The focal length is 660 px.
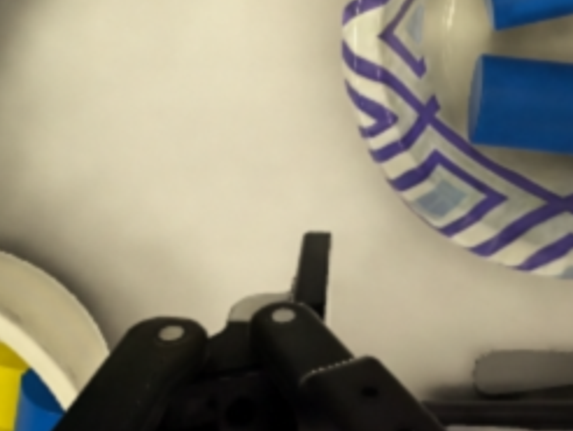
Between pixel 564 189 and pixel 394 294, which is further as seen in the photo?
pixel 394 294

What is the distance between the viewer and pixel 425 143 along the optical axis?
203mm

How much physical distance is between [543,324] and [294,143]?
11.9 centimetres

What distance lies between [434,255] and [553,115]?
0.078 metres

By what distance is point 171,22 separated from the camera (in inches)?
9.00

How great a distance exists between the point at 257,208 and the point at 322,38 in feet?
0.229

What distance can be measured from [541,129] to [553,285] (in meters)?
0.079

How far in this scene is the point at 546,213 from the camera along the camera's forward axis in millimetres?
209

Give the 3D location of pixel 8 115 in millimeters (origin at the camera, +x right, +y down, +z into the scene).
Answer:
(-103, -38, 253)

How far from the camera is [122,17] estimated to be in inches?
9.09

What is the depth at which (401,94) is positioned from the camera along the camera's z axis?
7.75 inches

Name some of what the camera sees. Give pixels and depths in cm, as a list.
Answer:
- blue cylinder [557, 122]: 18.9 cm
- silver spoon [557, 369]: 25.6 cm

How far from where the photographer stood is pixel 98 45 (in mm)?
236

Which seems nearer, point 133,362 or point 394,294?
point 133,362

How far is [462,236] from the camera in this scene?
201 millimetres

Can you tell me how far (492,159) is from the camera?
0.723 feet

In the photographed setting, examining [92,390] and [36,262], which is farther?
[36,262]

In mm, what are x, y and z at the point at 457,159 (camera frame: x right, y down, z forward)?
(57, -19, 212)
